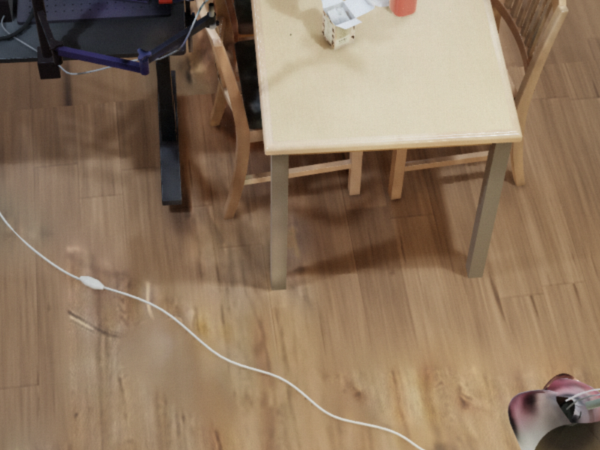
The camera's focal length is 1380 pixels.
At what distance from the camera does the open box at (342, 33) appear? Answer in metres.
4.17 metres
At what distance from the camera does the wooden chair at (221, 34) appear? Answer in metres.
4.54 metres
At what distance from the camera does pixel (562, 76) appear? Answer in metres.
5.20 metres
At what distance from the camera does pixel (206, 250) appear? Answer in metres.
4.70 metres
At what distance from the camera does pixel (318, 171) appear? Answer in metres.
4.70 metres
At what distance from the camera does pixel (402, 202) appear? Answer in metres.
4.83 metres
